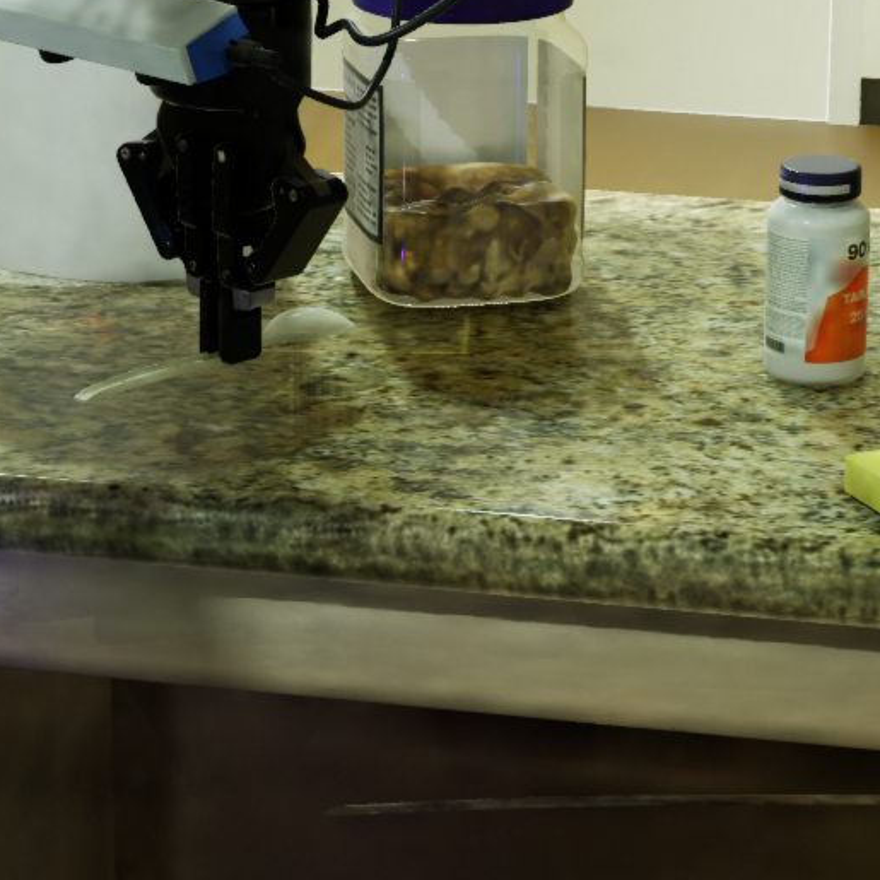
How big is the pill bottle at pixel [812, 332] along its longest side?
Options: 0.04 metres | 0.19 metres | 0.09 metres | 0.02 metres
0.09 metres

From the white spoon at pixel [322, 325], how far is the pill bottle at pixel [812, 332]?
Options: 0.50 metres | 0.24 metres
0.24 metres

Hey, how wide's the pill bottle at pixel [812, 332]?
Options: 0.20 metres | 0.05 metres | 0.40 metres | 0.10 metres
0.05 metres

